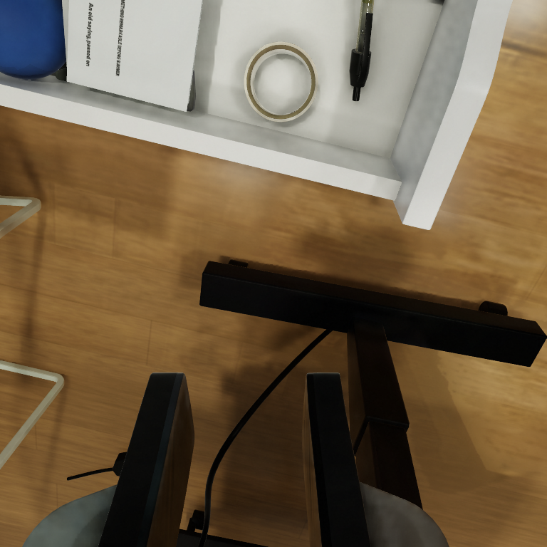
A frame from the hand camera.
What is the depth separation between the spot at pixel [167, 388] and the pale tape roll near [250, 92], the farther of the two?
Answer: The depth of the pale tape roll near [250, 92] exceeds that of the spot at pixel [167, 388] by 0.204 metres.
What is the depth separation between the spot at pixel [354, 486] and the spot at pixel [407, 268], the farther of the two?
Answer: The depth of the spot at pixel [407, 268] exceeds that of the spot at pixel [354, 486] by 0.843 metres.
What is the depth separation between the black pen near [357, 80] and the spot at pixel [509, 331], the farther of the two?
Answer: The depth of the spot at pixel [509, 331] exceeds that of the black pen near [357, 80] by 0.498 metres.
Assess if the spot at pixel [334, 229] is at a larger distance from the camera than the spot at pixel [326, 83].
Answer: Yes.
